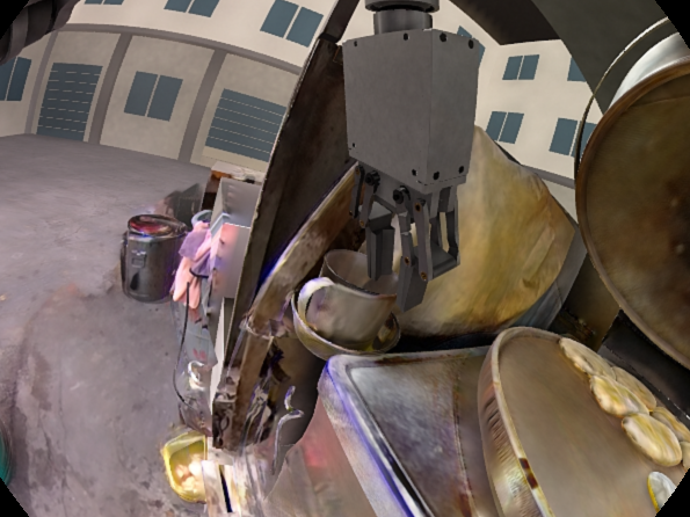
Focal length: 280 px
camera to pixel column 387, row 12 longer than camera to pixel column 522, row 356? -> no
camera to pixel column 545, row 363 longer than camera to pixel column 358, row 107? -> yes
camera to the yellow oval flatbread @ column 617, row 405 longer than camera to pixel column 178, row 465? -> no
